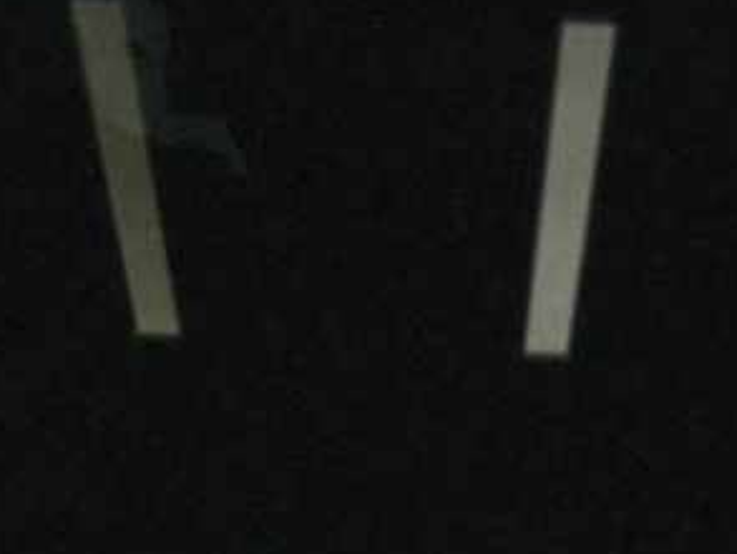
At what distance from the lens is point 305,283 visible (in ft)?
0.30

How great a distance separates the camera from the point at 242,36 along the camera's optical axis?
0.08 metres

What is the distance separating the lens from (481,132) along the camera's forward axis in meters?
0.08

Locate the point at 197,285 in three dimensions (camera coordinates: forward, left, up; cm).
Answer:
(9.3, 1.0, 0.0)

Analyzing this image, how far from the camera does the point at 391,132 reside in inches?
3.28

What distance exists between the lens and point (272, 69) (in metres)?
0.08

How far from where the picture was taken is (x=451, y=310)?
9.3cm

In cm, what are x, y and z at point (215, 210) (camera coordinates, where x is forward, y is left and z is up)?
(8.9, 0.9, 0.4)

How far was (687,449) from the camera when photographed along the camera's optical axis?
102 millimetres

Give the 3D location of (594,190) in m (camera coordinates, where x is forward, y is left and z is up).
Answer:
(0.085, -0.013, 0.005)

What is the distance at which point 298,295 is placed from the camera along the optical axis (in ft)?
0.31

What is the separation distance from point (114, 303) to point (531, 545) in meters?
0.04

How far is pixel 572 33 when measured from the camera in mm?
77

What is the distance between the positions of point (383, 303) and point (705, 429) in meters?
0.02
